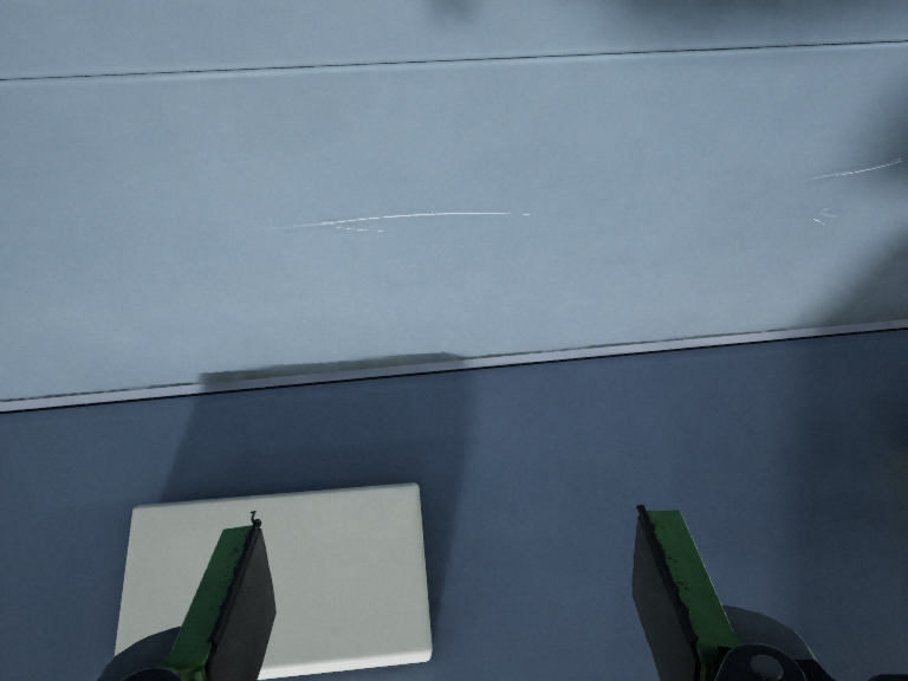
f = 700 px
* **left/right shift for the spot at x=631, y=609:** 13.4 centimetres right
* **L/R of the spot at x=128, y=354 w.r.t. gripper:** left
* **end effector lateral offset to the spot at x=154, y=512:** 20.3 centimetres left
* **depth to the spot at x=154, y=512:** 48.2 centimetres
* **vertical gripper jog to the spot at x=631, y=609 in wrist frame:** 27.8 centimetres down
